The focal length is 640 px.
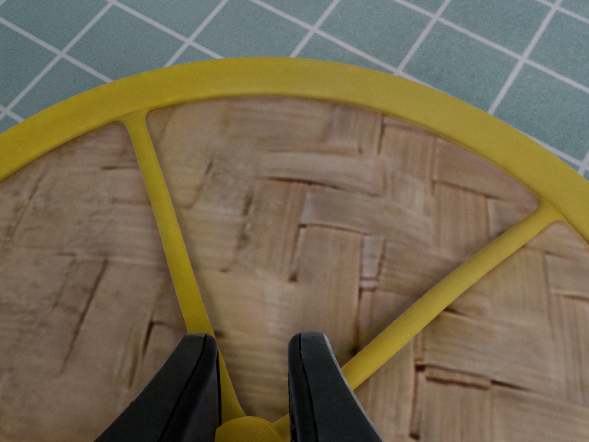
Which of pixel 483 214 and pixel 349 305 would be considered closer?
pixel 349 305

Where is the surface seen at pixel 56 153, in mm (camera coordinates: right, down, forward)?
(-62, -18, 168)

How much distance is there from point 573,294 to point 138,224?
10.1 cm

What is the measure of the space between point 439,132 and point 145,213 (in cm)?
8.0

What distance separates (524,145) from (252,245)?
0.263 feet

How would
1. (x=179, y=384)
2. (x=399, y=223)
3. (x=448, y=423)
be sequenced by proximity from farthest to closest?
(x=399, y=223)
(x=448, y=423)
(x=179, y=384)

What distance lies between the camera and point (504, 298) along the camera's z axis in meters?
0.143

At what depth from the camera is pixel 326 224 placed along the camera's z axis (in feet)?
0.480

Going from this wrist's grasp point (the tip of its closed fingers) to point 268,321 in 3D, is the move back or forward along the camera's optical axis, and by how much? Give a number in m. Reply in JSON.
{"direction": "forward", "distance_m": 0.020}

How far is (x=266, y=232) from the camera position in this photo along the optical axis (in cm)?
14.3

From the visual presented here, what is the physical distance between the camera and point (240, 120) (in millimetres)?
169

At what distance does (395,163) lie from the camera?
0.162 meters

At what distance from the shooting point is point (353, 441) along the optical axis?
7.7 centimetres

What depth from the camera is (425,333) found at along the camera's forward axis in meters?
0.135

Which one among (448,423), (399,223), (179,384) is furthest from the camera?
(399,223)

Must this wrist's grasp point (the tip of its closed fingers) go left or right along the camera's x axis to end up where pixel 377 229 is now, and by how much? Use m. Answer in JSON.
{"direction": "right", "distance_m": 0.027}

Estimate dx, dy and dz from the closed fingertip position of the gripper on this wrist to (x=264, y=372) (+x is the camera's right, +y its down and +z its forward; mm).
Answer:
(2, 3, 14)

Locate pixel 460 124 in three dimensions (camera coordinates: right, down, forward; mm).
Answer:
(45, -26, 173)

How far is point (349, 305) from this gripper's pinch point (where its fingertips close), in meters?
0.031

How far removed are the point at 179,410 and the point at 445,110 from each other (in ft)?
0.393

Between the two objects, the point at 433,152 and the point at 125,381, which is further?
the point at 433,152

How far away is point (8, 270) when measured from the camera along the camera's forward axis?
0.147m

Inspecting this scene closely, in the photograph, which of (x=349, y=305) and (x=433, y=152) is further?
(x=433, y=152)

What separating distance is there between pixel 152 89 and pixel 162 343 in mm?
76

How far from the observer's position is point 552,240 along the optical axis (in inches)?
6.13

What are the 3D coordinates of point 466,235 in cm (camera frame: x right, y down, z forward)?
(4.0, 0.3, 15.1)

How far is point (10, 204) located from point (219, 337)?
0.221ft
